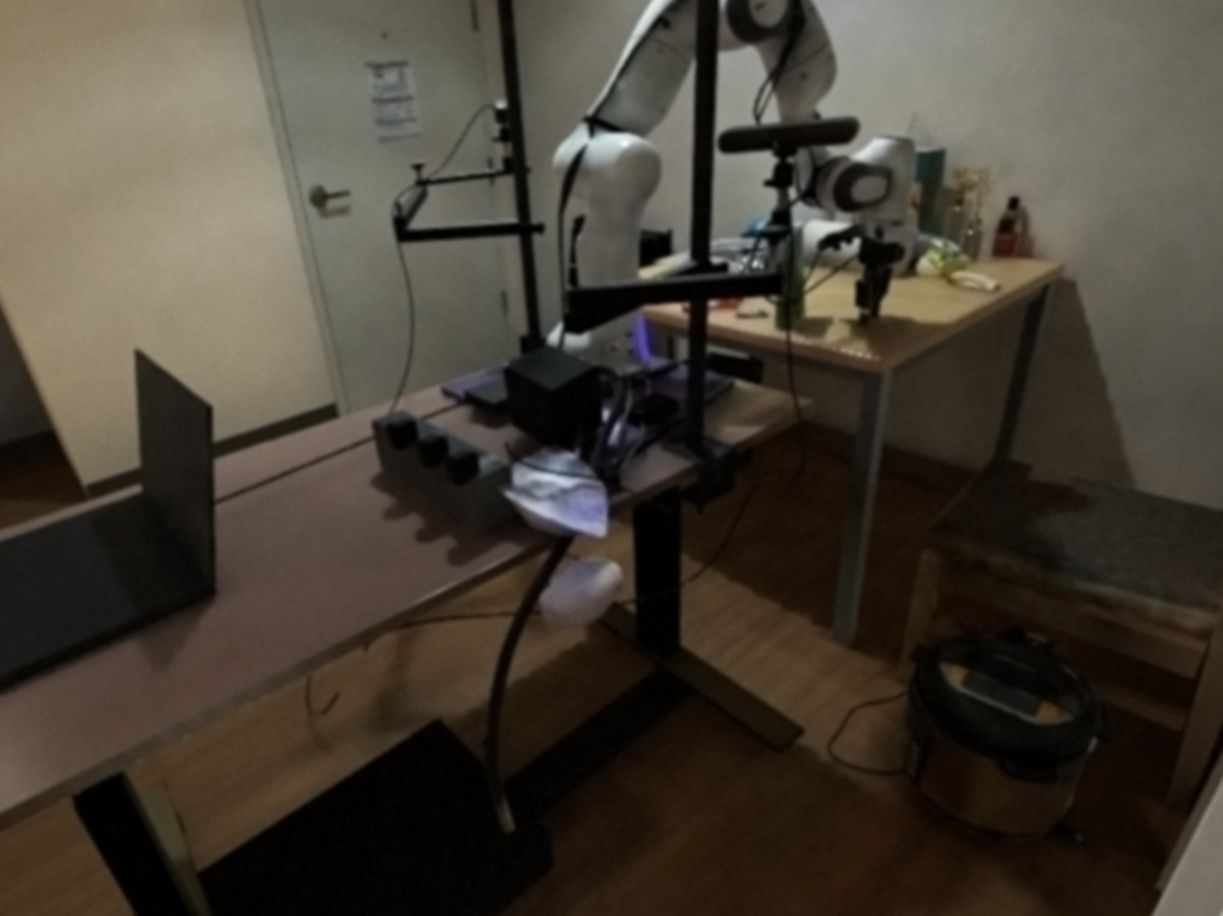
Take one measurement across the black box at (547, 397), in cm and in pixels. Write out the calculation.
Physical size ≈ 14.9 cm
Endpoints: (509, 404), (601, 389)
Size in the image = sqrt((601 - 509)^2 + (404 - 389)^2) = 93 px
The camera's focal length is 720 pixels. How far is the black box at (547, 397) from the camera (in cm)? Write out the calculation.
Distance from the camera = focal length * physical size / size in the image = 720 * 14.9 / 93 = 115.4 cm
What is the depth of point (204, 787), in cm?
152.7
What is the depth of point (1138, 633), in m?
1.226
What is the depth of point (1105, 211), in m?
1.745
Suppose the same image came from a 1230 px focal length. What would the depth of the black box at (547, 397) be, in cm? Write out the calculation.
Distance from the camera = focal length * physical size / size in the image = 1230 * 14.9 / 93 = 197.1 cm
